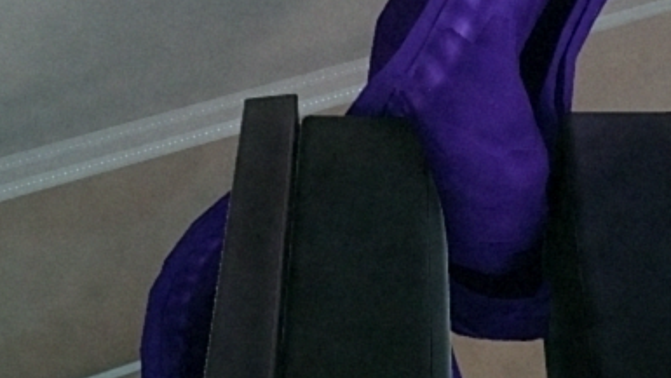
How much is the distance from the spot at (x=197, y=229) to the spot at (x=345, y=232) in cm? 3.1cm.
I'm trying to figure out how much farther back the spot at (x=197, y=229) is than the spot at (x=244, y=187). Any idea in cm? 2.4cm.
is the camera less than 5cm away from the spot at (x=345, y=232)
Reply YES or NO. NO.
Q: distance between the spot at (x=476, y=218) and the spot at (x=244, y=187) in cm? 1.8cm.
Give an estimate of the distance between the spot at (x=497, y=375) and the spot at (x=467, y=344). In cm, please. 1.7cm.
How far from the camera would you say the spot at (x=476, y=218) is in cm? 10.3cm.
Which one is less deep in the scene, the spot at (x=656, y=361) or the spot at (x=467, y=344)? The spot at (x=656, y=361).
How far into the scene is the spot at (x=497, y=375), counting from the camera in cm? 43.4cm.
